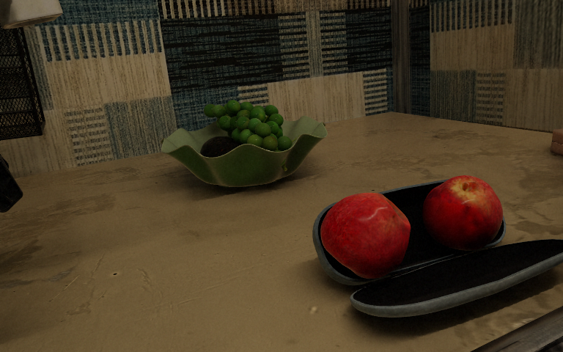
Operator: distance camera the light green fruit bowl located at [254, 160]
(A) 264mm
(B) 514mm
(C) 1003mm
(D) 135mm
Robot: B
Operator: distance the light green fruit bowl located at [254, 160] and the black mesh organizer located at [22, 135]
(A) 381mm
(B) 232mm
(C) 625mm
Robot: A
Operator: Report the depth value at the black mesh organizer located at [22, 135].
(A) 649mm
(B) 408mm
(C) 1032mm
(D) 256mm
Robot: A
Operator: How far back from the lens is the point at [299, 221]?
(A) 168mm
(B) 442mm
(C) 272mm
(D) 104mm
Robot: B
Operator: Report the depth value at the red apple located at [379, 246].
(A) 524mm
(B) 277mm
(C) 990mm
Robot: B
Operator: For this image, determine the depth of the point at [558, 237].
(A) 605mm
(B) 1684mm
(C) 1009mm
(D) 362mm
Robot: D
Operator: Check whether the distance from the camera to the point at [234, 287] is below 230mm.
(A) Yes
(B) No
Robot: B
